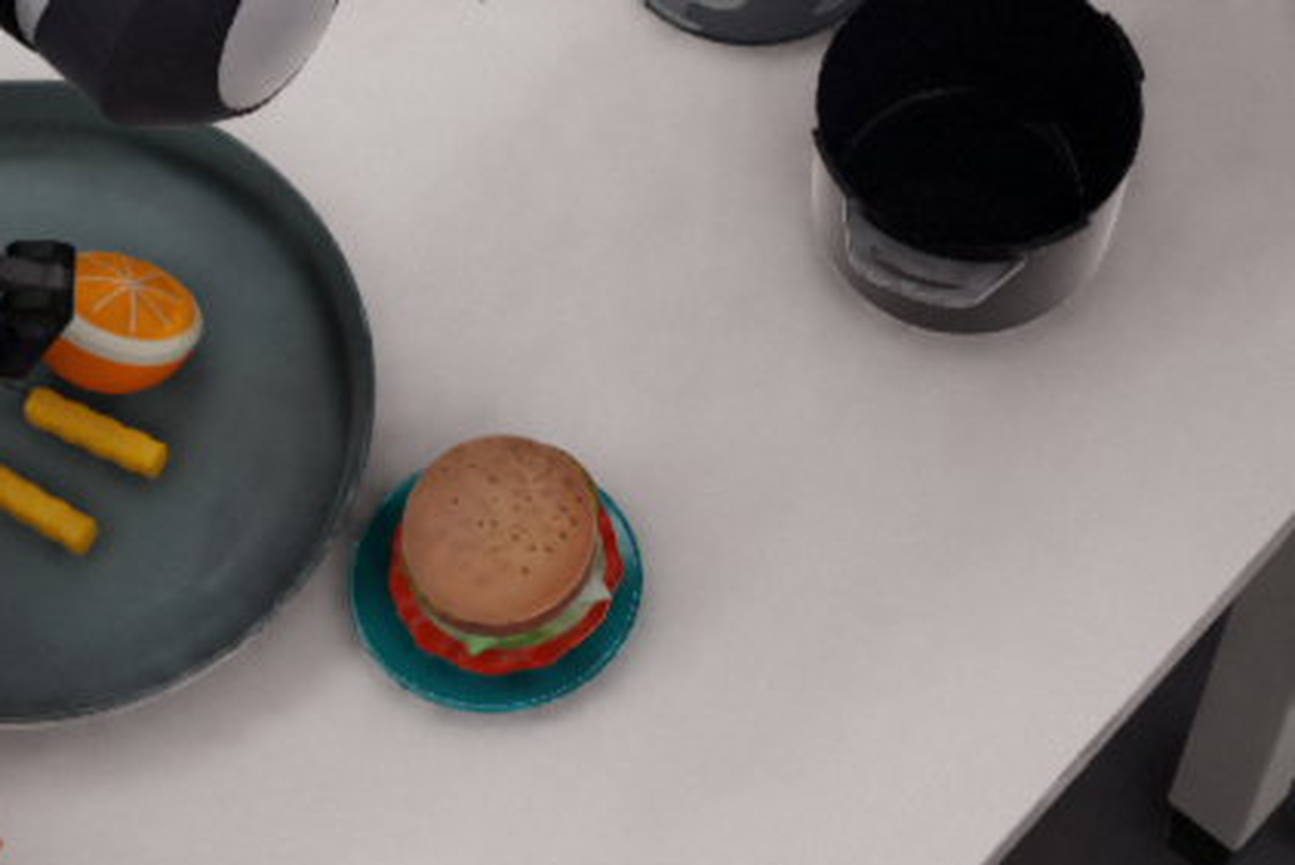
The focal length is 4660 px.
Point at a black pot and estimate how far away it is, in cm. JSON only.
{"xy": [942, 177], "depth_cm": 169.1}
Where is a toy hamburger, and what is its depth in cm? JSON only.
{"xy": [521, 503], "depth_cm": 156.8}
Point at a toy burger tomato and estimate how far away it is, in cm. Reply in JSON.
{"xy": [506, 657], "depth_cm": 159.9}
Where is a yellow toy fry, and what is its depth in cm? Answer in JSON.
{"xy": [29, 500], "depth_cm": 162.5}
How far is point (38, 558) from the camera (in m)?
1.629
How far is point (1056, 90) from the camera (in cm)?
168.6
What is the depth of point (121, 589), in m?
1.625
